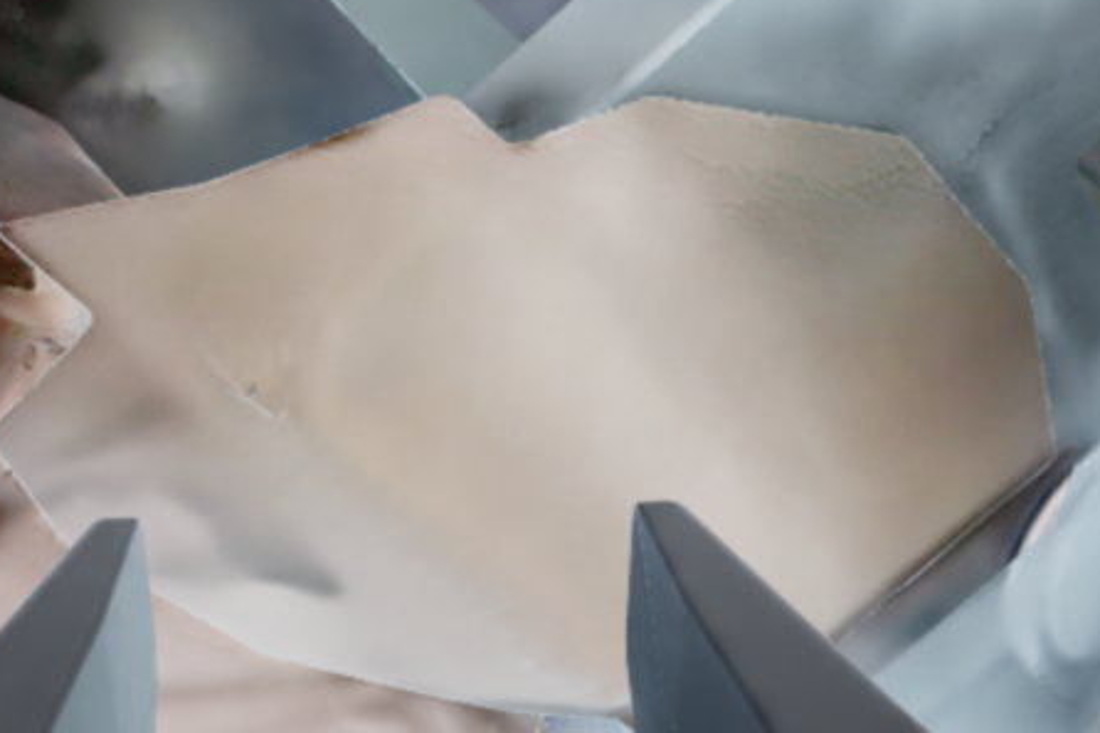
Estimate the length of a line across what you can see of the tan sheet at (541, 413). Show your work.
True size ≈ 31.5 cm
Edge pixels: (10, 407), (1050, 419)
Apparent size = √((1050 − 10)² + (419 − 407)²) = 1040 px
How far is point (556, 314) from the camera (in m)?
0.424
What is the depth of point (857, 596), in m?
0.520
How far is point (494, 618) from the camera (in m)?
0.485
